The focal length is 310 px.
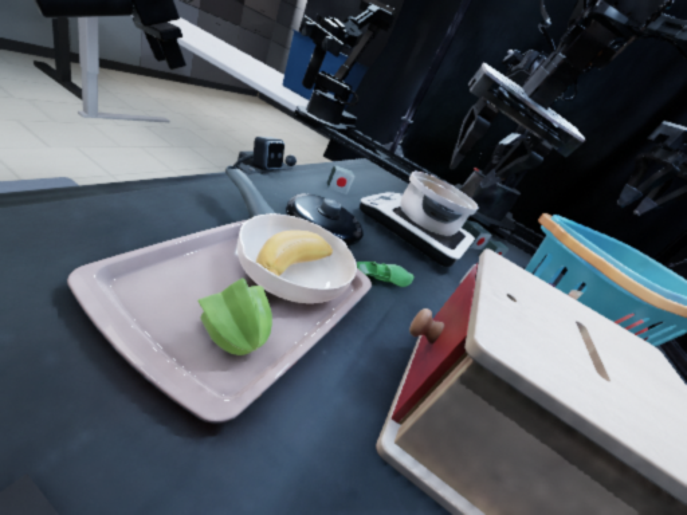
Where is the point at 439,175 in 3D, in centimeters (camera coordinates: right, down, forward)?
(30.3, -26.0, 96.3)

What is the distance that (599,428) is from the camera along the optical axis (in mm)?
131

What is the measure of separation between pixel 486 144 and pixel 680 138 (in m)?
0.51

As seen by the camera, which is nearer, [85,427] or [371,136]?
[85,427]

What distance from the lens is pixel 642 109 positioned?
71.7cm

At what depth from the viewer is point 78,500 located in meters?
0.13

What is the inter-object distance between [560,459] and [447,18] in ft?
3.39

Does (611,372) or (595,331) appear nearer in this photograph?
(611,372)

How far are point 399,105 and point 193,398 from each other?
101.0 cm

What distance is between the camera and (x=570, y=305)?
0.24 meters

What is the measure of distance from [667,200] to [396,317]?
515 millimetres

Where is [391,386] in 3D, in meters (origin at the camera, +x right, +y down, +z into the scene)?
(0.038, 0.104, 0.245)

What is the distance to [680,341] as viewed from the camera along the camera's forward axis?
589 mm

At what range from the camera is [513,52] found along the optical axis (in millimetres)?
400

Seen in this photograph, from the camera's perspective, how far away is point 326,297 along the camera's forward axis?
10.32 inches

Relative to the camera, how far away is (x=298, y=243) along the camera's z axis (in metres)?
0.29

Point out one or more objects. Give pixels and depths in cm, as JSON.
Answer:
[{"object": "white slab", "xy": [448, 252], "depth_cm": 43.5}, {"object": "small block", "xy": [340, 175], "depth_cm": 53.0}, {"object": "yellow banana", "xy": [275, 250], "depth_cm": 27.0}, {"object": "white pot", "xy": [454, 209], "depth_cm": 44.0}]
